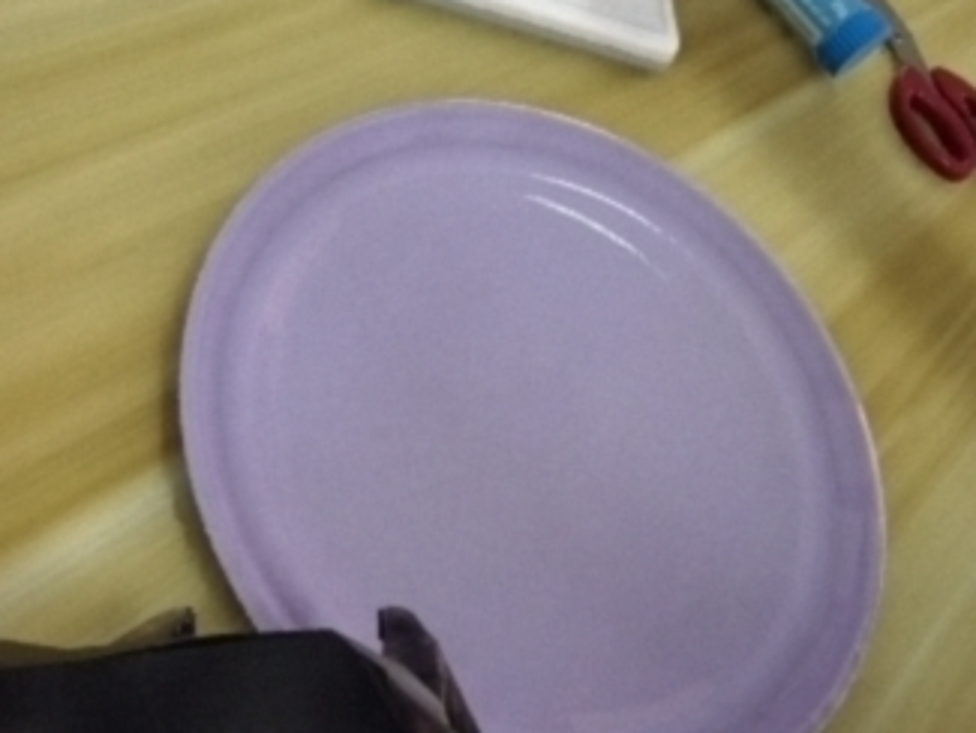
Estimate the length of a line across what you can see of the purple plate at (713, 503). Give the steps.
Actual size ≈ 19.4 cm
Edges: (225, 224), (854, 678)
Apparent size = sqrt((854 - 225)^2 + (678 - 224)^2) = 776 px
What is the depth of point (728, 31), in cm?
32.3
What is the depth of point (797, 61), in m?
0.329
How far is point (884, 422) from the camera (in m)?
0.254
